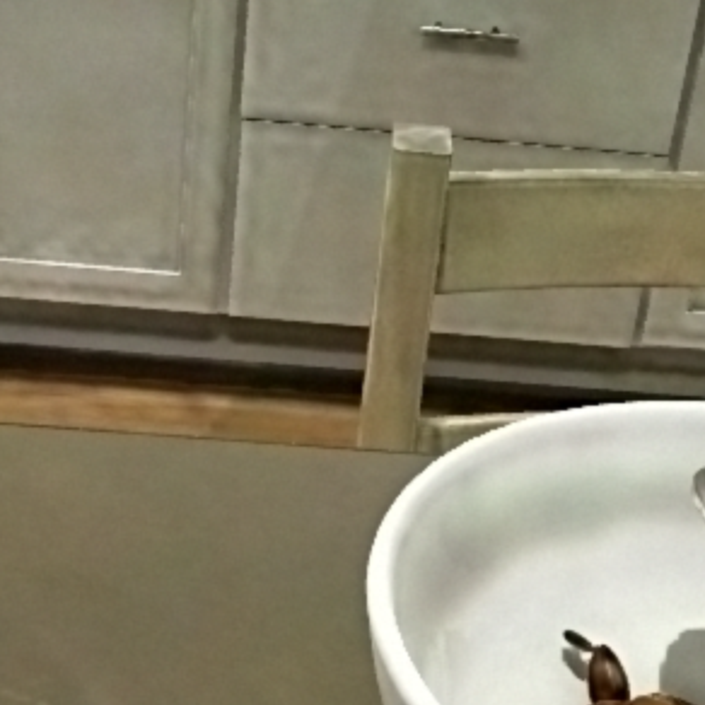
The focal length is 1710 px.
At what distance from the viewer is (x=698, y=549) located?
0.366 meters

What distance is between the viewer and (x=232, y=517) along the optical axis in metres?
0.441

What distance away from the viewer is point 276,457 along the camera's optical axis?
1.550ft

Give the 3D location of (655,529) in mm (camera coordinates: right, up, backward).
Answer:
(65, -38, -363)

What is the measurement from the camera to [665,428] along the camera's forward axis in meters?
0.361

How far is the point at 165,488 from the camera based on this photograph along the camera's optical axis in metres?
0.451

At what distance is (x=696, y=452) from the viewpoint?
0.363 meters

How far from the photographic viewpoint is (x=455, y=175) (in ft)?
2.126

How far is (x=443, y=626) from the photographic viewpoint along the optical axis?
1.066 feet

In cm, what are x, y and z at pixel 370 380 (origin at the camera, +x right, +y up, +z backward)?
(0.7, -1.0, -64.0)

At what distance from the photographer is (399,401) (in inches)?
25.28
